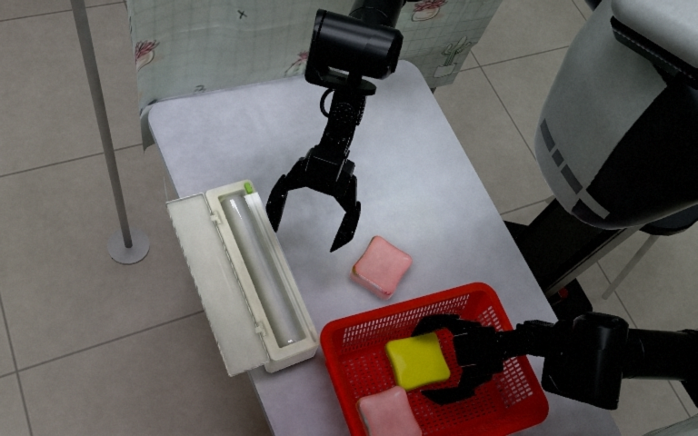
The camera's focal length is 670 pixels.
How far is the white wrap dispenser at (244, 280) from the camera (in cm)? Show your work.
Real span ~ 34.4 cm
Endpoints: (211, 189), (278, 370)
Span in pixels = sqrt((278 - 211)**2 + (370 - 189)**2) = 193 px
Distance from the camera = focal length * real span / span in pixels = 670 * 34.4 / 193 = 119.4 cm
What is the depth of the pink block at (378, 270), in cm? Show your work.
Real span ~ 9.6 cm
Endpoints: (367, 288), (394, 247)
Span in pixels = sqrt((394 - 367)**2 + (288 - 247)**2) = 49 px
Distance from the camera = focal length * real span / span in pixels = 670 * 9.6 / 49 = 131.3 cm
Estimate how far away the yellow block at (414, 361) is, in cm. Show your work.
Real span ~ 9.7 cm
Endpoints: (391, 368), (442, 354)
Span in pixels = sqrt((442 - 391)**2 + (368 - 354)**2) = 53 px
Distance from the camera = focal length * real span / span in pixels = 670 * 9.7 / 53 = 122.6 cm
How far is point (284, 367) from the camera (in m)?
1.151
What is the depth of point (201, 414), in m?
1.809
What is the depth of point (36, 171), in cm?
203.7
